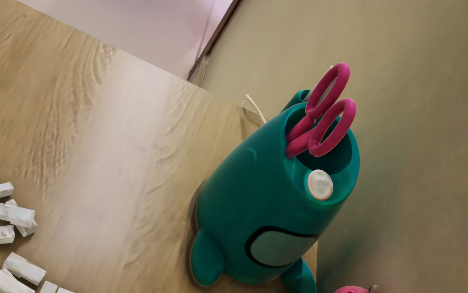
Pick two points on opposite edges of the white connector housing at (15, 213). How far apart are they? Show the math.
Actual size ~ 1.2 cm
Edges: (13, 224), (17, 206)
Apparent size = sqrt((17 - 13)**2 + (224 - 206)**2) = 18 px
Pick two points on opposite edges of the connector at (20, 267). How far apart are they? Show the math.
Actual size ~ 2.6 cm
Edges: (6, 259), (41, 279)
Apparent size = sqrt((41 - 6)**2 + (279 - 259)**2) = 40 px
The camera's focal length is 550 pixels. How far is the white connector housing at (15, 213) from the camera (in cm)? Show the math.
Distance from the camera = focal length * actual size / apparent size = 550 * 1.2 / 18 = 36.7 cm
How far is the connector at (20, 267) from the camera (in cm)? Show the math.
Distance from the camera = focal length * actual size / apparent size = 550 * 2.6 / 40 = 35.8 cm
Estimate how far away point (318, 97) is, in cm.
37.8
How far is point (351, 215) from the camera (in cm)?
46.4
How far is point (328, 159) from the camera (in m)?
0.429
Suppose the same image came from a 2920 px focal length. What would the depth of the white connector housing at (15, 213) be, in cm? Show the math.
Distance from the camera = focal length * actual size / apparent size = 2920 * 1.2 / 18 = 194.7 cm
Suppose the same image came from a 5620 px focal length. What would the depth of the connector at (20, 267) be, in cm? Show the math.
Distance from the camera = focal length * actual size / apparent size = 5620 * 2.6 / 40 = 365.3 cm
